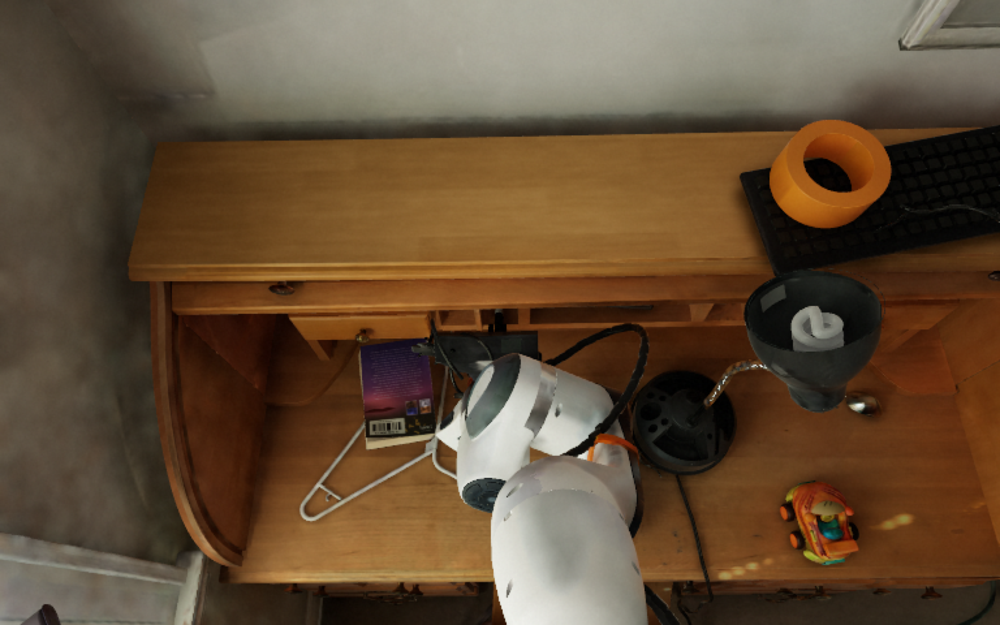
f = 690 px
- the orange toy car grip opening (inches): 3.9
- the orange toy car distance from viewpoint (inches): 40.9
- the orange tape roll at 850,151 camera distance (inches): 32.0
